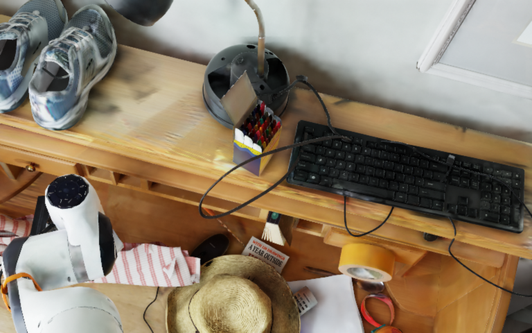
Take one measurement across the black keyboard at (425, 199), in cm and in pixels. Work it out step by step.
Real size ~ 44.1 cm
Edges: (288, 169), (523, 221)
Apparent size = sqrt((523 - 288)**2 + (221 - 169)**2) = 241 px
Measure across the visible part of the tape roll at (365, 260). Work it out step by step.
Real size ~ 11.5 cm
Edges: (340, 257), (393, 267)
Apparent size = sqrt((393 - 340)**2 + (267 - 257)**2) = 54 px
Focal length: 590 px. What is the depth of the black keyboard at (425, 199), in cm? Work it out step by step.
Distance = focal length * real size / apparent size = 590 * 44.1 / 241 = 108.0 cm
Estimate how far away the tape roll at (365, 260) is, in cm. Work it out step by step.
Distance = focal length * real size / apparent size = 590 * 11.5 / 54 = 125.6 cm
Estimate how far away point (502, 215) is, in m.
1.082
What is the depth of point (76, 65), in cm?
104.2
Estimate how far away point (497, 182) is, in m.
1.106
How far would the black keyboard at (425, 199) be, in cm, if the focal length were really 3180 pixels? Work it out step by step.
Distance = focal length * real size / apparent size = 3180 * 44.1 / 241 = 581.9 cm
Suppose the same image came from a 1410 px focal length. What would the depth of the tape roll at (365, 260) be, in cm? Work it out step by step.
Distance = focal length * real size / apparent size = 1410 * 11.5 / 54 = 300.3 cm
